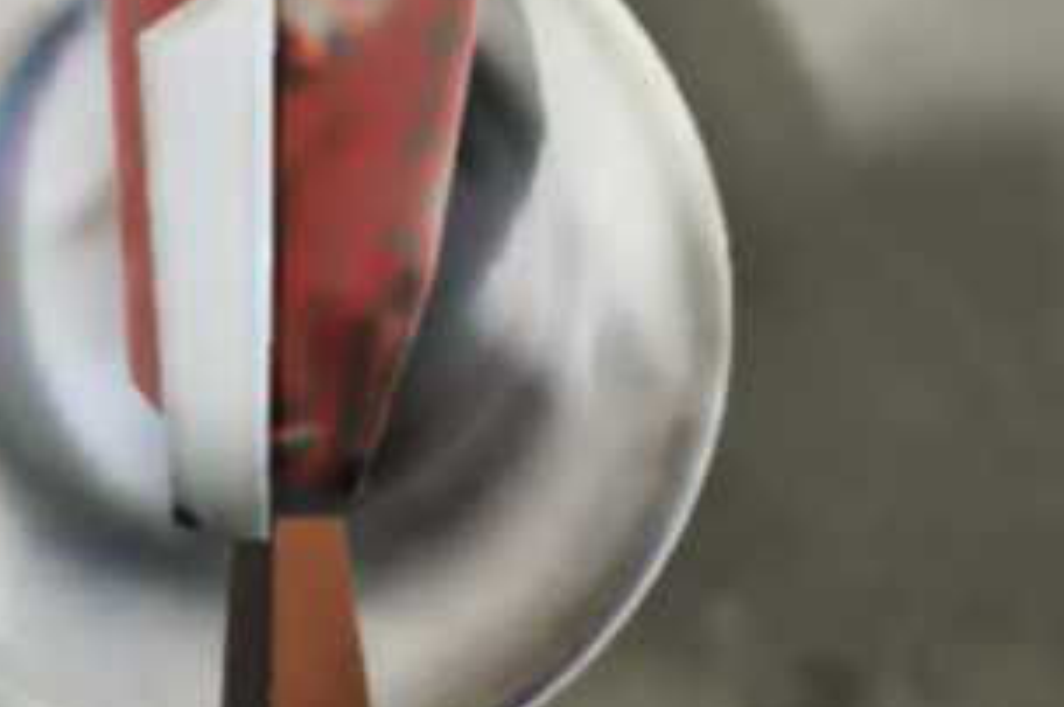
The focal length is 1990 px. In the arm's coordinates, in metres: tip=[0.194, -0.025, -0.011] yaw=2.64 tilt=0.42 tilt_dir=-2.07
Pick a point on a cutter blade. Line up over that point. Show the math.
Cutter blade: at (190, 222)
Going straight down, the gripper lands at: (173, 462)
Gap right in the picture ≈ 0.003 m
Gap up in the picture ≈ 0.027 m
Picture right, in the arm's axes = (cos(yaw), sin(yaw)) = (cos(2.64), sin(2.64)) = (-0.877, 0.481)
Picture up, in the arm's axes = (-sin(yaw), cos(yaw)) = (-0.481, -0.877)
Move = gap right × picture right + gap up × picture up = 0.003 × (-0.877, 0.481) + 0.027 × (-0.481, -0.877) = (-0.016, -0.022) m
Goal = tip + move = (0.194, -0.025) + (-0.016, -0.022) = (0.178, -0.047) m
Distance to move = √((-0.016)² + (-0.022)²) = 0.027 m
Lined up already (within 0.02 m)? 0.027 ≥ 0.02, so no
